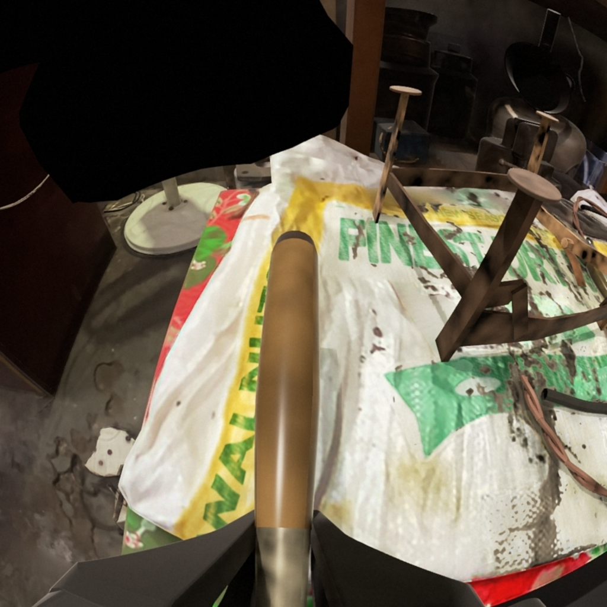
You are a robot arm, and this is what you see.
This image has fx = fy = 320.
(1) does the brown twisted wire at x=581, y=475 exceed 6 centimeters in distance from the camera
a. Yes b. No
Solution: a
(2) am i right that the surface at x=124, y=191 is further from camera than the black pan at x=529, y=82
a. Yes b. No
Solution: b
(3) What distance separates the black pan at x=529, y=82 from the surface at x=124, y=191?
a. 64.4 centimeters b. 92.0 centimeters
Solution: b
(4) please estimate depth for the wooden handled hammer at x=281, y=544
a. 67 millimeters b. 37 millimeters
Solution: a
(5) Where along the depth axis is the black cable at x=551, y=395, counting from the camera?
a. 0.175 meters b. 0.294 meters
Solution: a
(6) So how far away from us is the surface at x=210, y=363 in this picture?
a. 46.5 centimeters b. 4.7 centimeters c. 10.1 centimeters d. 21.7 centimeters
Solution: d
